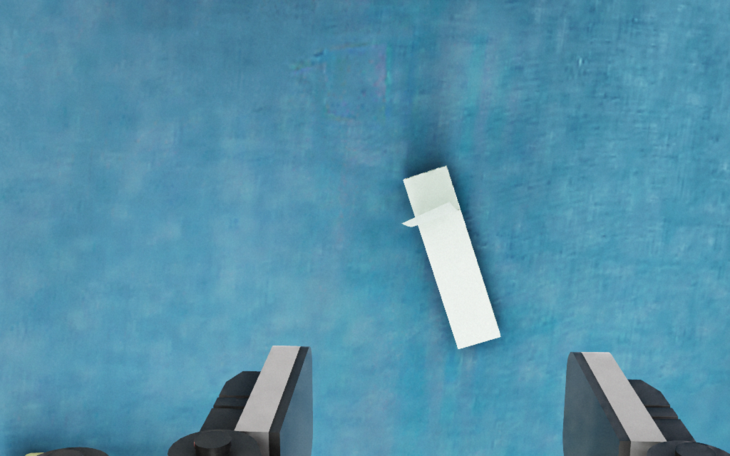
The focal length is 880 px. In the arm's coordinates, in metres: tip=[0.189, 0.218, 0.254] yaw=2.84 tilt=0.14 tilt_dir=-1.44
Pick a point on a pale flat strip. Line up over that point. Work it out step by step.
Pale flat strip: at (424, 199)
Where the gripper would land: (450, 249)
Offset right in the picture ≈ -0.011 m
Offset up in the picture ≈ 0.022 m
Picture right, in the arm's axes = (cos(yaw), sin(yaw)) = (cos(2.84), sin(2.84)) = (-0.955, 0.297)
Picture up, in the arm's axes = (-sin(yaw), cos(yaw)) = (-0.297, -0.955)
Move = offset right × picture right + offset up × picture up = -0.011 × (-0.955, 0.297) + 0.022 × (-0.297, -0.955) = (0.004, -0.024) m
Target = tip + move = (0.189, 0.218) + (0.004, -0.024) = (0.193, 0.194) m
Length of the move = √(0.004² + (-0.024)²) = 0.024 m
Lined up to begin with (within 0.02 m)? 0.024 ≥ 0.02, so no
